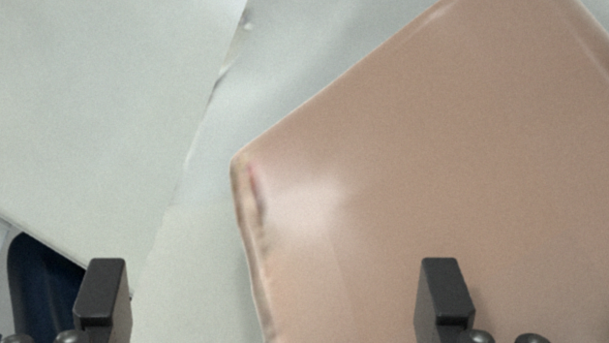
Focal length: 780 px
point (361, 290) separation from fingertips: 6.0 centimeters
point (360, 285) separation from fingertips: 6.1 centimeters
